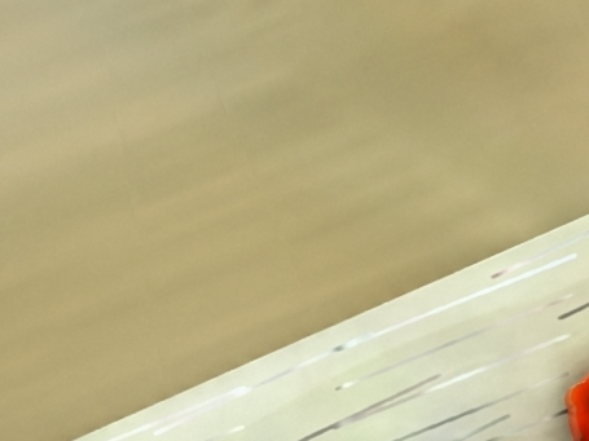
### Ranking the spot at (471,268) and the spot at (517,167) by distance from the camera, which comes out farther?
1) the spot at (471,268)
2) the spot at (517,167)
2

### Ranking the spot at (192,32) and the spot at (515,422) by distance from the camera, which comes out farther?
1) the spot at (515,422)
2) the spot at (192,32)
2

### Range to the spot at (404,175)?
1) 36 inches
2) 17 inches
2

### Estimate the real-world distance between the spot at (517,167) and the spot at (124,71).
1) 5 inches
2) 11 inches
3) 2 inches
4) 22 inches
1

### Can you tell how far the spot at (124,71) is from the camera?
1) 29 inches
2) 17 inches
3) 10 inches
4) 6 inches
2

